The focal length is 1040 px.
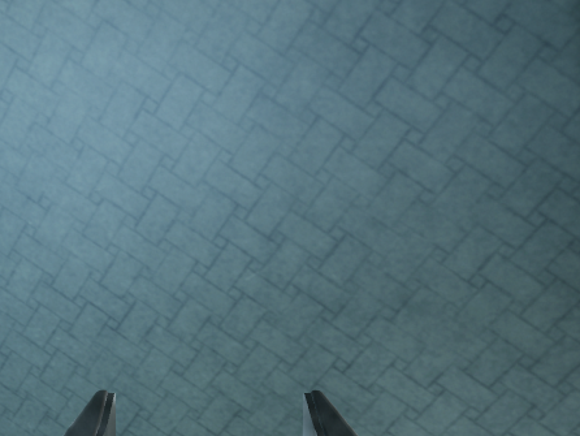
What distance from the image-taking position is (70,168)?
256mm

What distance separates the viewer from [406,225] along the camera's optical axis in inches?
9.47

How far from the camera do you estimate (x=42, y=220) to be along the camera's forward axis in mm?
266

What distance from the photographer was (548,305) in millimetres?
241

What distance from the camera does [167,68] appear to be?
23.7 cm

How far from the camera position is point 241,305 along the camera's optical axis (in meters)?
0.263

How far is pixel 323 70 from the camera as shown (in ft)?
0.747

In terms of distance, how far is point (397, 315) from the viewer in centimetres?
25.2

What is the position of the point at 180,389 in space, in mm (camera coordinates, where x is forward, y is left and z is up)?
(281, 30, -46)

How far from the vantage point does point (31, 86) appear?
9.77 inches
